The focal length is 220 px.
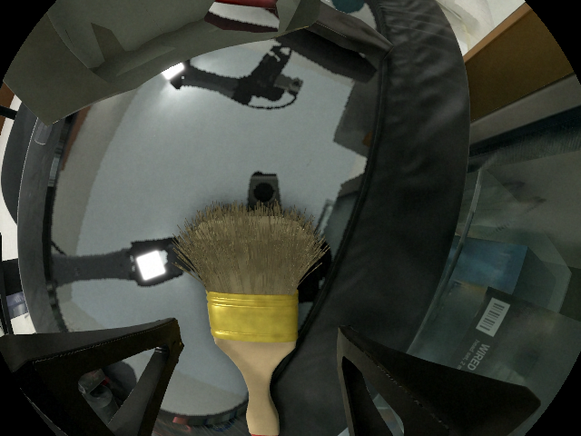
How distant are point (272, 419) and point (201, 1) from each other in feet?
0.594

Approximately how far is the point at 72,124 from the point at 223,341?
0.221 m

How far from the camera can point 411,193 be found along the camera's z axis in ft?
0.363

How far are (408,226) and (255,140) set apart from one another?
3.87 inches

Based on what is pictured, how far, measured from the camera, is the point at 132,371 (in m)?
0.121

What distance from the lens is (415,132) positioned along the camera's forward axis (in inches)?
4.34

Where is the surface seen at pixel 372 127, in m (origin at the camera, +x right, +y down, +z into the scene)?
(0.049, -0.054, 0.117)

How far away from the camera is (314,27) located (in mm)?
100

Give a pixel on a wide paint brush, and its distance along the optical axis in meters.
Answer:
[259, 263], 0.096 meters

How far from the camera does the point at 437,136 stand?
110 millimetres

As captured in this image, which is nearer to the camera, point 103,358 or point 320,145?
point 103,358

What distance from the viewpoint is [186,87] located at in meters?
0.116

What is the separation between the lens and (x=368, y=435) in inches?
1.69

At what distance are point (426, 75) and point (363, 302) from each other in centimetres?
15.4

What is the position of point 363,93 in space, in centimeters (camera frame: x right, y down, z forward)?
(4.5, -7.7, 11.6)

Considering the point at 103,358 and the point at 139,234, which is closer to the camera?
the point at 103,358

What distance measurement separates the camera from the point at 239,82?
0.380 ft
